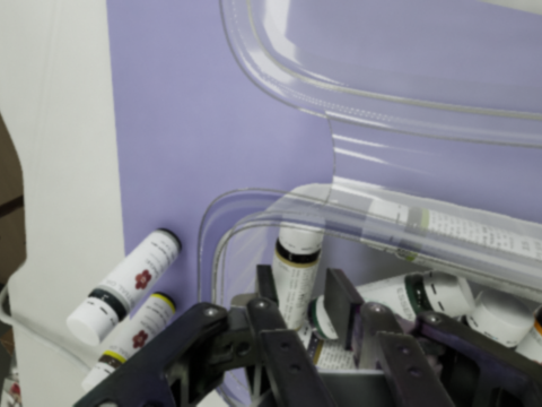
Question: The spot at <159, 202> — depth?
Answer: Depth: 0.21 m.

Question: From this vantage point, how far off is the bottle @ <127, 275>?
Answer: Roughly 0.18 m.

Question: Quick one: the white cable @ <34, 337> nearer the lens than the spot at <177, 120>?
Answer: no

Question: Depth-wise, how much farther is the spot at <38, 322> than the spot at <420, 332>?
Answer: Roughly 0.26 m.

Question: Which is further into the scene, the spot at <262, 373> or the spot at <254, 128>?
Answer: That's the spot at <254, 128>.

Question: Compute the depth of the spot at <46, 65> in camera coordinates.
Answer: I'd say 0.18 m.

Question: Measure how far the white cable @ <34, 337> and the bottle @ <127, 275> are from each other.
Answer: The distance is about 0.30 m.

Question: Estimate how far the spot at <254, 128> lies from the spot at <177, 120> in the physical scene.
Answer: Roughly 0.04 m in a straight line.

